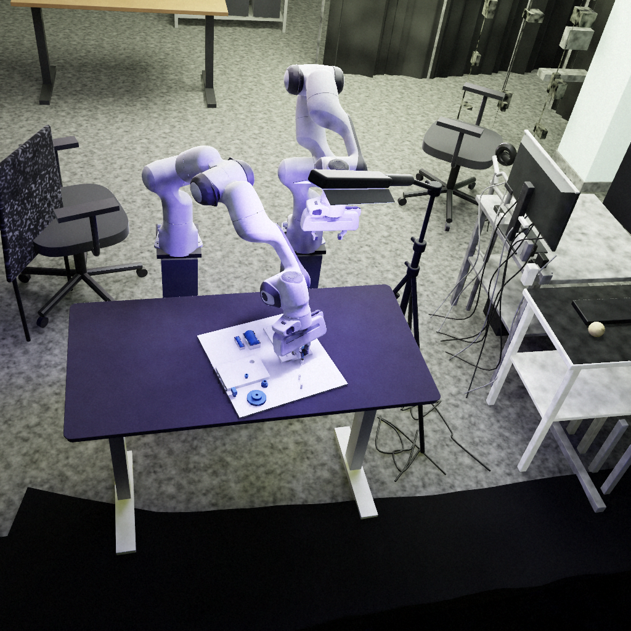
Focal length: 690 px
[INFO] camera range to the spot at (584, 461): 310 centimeters.
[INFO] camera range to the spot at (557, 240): 281 centimeters.
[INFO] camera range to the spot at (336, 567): 258 centimeters.
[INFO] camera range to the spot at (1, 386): 304 centimeters.
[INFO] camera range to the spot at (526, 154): 295 centimeters.
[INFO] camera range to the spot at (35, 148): 290 centimeters.
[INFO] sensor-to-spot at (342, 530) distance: 270 centimeters.
